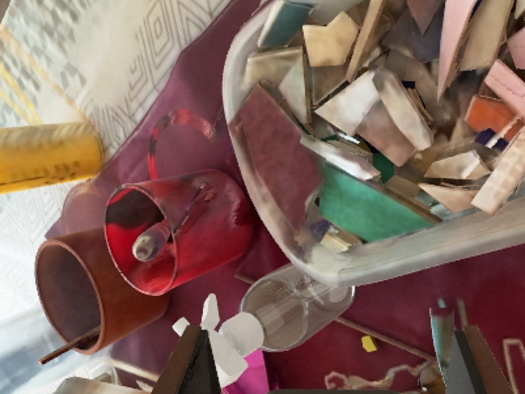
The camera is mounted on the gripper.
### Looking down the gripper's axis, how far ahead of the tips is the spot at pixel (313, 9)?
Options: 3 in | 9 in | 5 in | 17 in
9 in

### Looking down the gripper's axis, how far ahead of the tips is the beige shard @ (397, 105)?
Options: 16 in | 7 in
7 in

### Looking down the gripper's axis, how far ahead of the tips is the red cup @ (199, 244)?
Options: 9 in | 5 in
9 in

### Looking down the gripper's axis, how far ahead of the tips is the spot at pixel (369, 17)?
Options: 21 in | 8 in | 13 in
8 in

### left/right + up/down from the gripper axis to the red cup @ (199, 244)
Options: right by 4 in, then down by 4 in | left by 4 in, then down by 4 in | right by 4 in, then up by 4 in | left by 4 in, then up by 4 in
left by 4 in, then down by 4 in

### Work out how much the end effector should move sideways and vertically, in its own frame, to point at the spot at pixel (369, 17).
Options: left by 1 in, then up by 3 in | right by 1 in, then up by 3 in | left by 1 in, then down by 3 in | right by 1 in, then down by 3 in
right by 1 in, then up by 3 in

